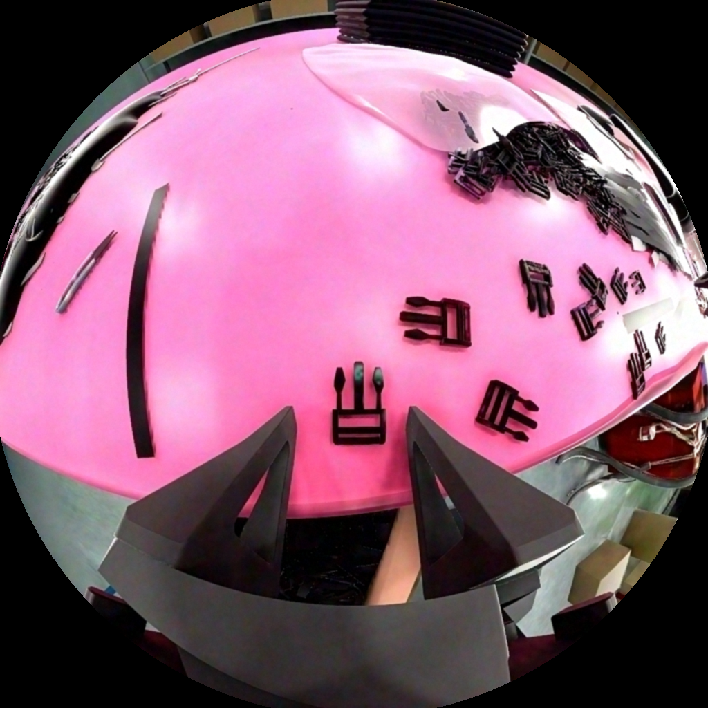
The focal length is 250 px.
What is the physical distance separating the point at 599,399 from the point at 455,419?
11.7cm

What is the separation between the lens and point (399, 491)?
10.0cm

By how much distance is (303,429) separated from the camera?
0.106m

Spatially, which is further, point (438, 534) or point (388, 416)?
point (388, 416)

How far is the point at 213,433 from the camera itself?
0.343ft

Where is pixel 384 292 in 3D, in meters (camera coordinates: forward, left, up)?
(0.118, -0.015, 0.030)

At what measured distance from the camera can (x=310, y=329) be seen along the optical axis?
0.115 metres

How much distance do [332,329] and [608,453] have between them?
142.5 centimetres

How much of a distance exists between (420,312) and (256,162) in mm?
166

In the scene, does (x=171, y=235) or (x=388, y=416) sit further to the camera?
(x=171, y=235)

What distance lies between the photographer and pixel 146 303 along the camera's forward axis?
0.118m

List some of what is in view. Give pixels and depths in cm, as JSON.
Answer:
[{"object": "clear plastic bag", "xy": [368, 75], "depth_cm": 14.4}, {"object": "black strip", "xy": [144, 252], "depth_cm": 12.3}, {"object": "metal thread snips", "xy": [86, 265], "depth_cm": 12.3}, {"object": "black buckle", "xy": [358, 400], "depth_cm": 10.3}]

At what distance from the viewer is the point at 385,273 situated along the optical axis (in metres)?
0.120

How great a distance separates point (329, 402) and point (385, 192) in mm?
127

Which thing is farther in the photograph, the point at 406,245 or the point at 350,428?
the point at 406,245

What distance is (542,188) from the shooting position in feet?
0.419

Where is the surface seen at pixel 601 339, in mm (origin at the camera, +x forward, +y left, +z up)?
(115, -174, 10)

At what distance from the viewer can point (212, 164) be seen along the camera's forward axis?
14.2cm
